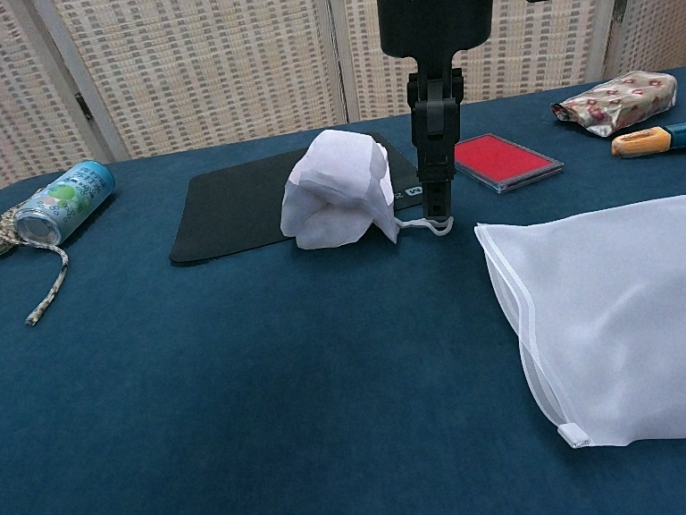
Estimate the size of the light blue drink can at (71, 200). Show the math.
Real span ≈ 14.7 cm
Edges: (23, 238), (110, 171)
Span in the image = √((110 - 23)² + (238 - 171)²) = 110 px
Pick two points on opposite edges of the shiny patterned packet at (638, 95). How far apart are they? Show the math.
Real span ≈ 12.9 cm
Edges: (576, 121), (676, 80)
Span in the image = √((676 - 576)² + (121 - 80)²) = 108 px
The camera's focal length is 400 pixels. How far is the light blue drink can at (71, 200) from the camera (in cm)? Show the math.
Depth = focal length × real span / span in the image = 400 × 14.7 / 110 = 53.5 cm
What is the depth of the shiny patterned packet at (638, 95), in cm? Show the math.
Depth = focal length × real span / span in the image = 400 × 12.9 / 108 = 47.8 cm
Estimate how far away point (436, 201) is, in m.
0.313
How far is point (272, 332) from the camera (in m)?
0.310
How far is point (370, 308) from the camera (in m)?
0.313
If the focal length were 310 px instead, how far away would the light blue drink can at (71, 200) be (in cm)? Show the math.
Depth = focal length × real span / span in the image = 310 × 14.7 / 110 = 41.4 cm
